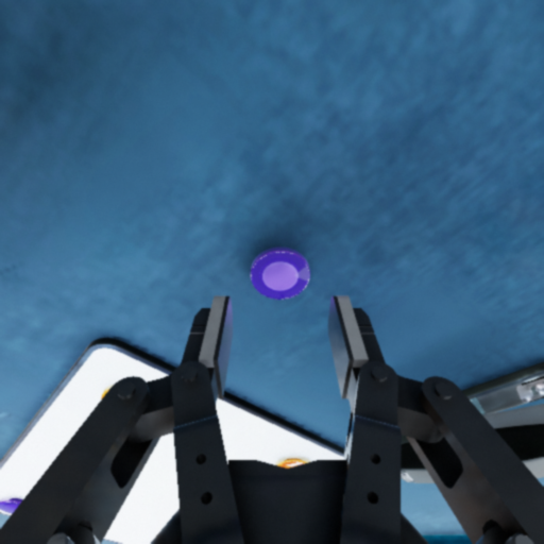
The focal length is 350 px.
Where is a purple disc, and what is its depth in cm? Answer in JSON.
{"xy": [276, 272], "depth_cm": 17.0}
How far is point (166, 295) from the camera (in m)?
0.19
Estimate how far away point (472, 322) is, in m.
0.20
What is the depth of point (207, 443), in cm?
8.8
